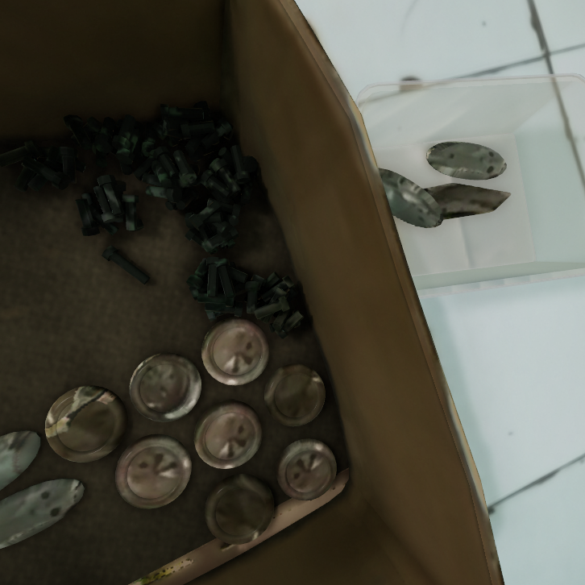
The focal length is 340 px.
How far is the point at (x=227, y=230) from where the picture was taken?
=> Somewhere near 19.6 centimetres.
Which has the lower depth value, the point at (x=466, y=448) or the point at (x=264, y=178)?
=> The point at (x=466, y=448) is closer to the camera.
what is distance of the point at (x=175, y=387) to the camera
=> 20.5 centimetres or so.
